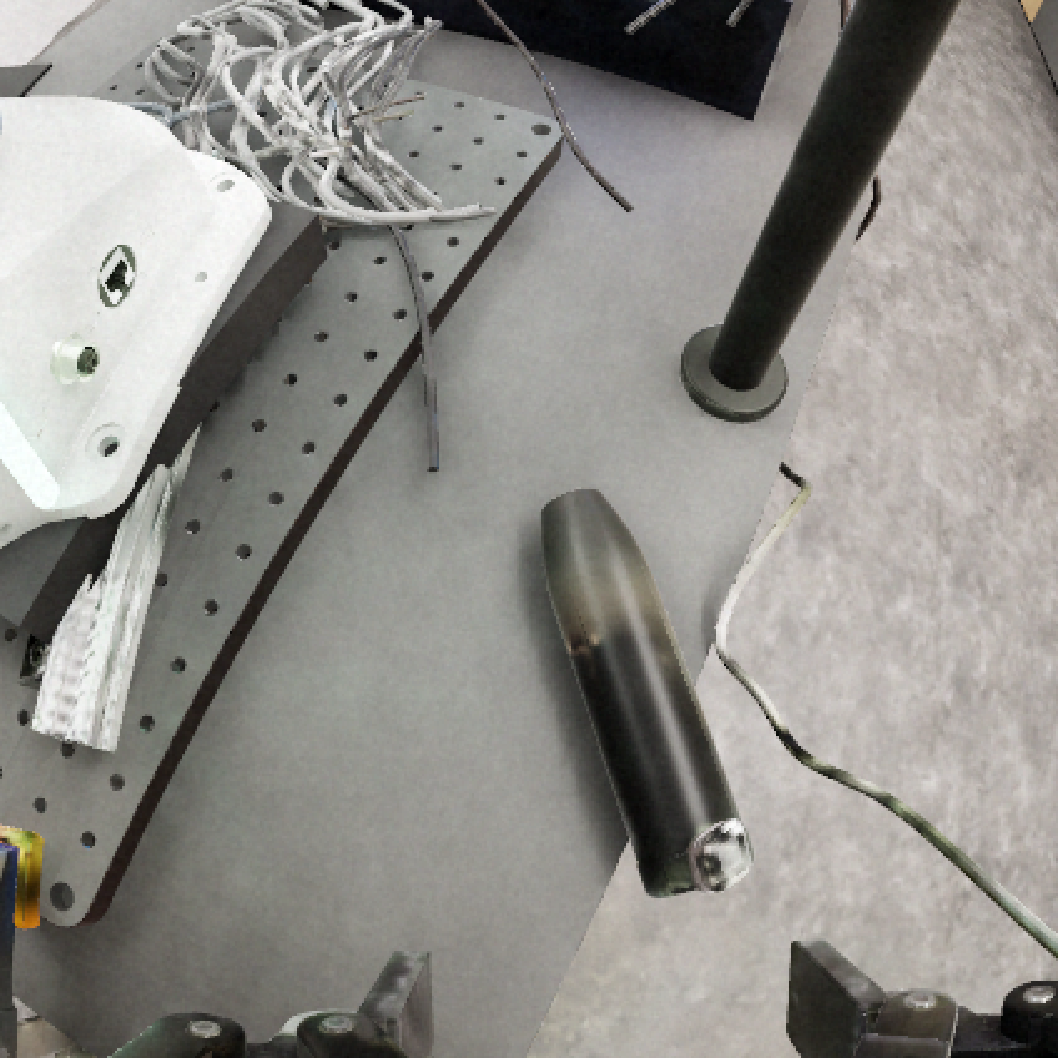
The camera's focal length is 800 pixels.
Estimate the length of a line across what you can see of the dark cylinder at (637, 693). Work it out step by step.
Real size ≈ 3.8 cm
Edges: (586, 711), (690, 676)
Size in pixels = √((690 - 586)² + (711 - 676)²) = 110 px
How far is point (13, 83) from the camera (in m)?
0.410
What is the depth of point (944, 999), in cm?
9.8
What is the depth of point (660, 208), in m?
0.388
